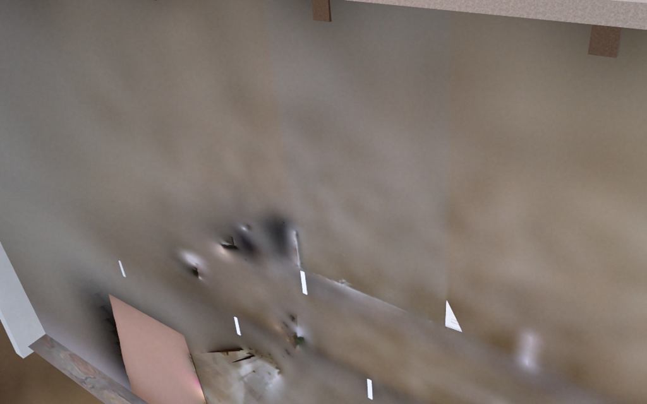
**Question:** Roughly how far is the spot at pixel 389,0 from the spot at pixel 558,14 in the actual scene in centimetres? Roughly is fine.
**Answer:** Approximately 33 centimetres.

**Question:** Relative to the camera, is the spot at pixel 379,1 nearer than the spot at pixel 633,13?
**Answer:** No.

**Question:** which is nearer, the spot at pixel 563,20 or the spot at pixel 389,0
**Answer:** The spot at pixel 563,20.

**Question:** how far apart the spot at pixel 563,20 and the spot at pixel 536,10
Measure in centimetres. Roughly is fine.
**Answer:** Approximately 5 centimetres.

